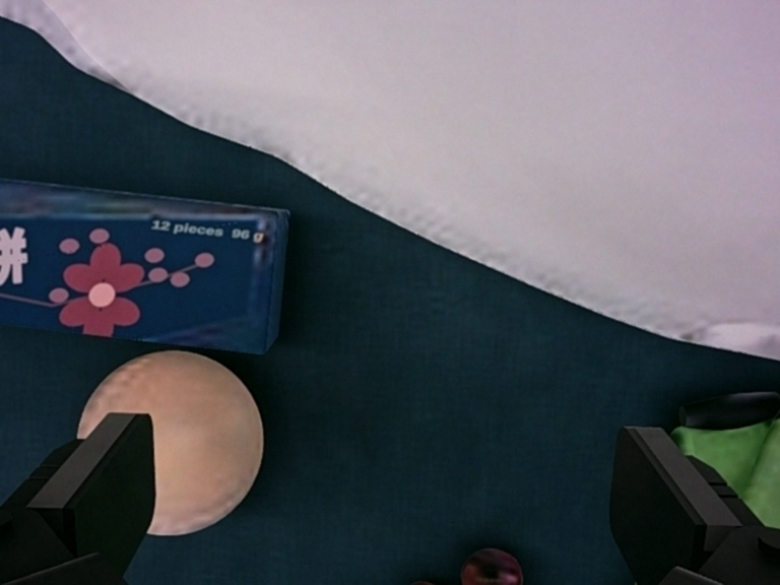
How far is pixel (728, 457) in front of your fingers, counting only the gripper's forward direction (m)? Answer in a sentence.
In the pointing direction, the distance still to close between the jaws and pixel (728, 457) is 0.128m.

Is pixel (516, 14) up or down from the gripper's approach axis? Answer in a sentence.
In the tool frame, the vertical direction toward pixel (516, 14) is up.

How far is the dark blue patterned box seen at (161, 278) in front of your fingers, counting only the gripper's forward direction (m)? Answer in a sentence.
In the pointing direction, the distance still to close between the jaws and the dark blue patterned box seen at (161, 278) is 0.119m.

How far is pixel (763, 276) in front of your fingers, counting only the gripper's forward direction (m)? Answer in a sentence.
In the pointing direction, the distance still to close between the jaws and pixel (763, 276) is 0.151m.

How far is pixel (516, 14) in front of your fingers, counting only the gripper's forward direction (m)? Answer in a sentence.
In the pointing direction, the distance still to close between the jaws and pixel (516, 14) is 0.164m.

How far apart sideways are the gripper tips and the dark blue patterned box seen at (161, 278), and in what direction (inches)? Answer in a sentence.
The lateral shift required before the jaws line up with the dark blue patterned box seen at (161, 278) is 3.0in left.

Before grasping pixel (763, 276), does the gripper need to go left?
No

